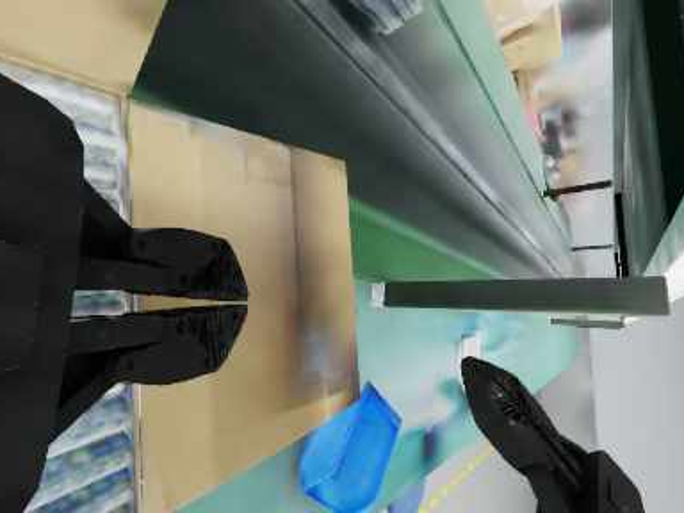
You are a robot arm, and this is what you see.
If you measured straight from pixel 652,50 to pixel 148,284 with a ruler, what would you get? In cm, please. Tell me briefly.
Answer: Around 61 cm.
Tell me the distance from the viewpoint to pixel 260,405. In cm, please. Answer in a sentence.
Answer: I'd say 24 cm.
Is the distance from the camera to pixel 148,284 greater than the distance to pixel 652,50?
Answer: No.
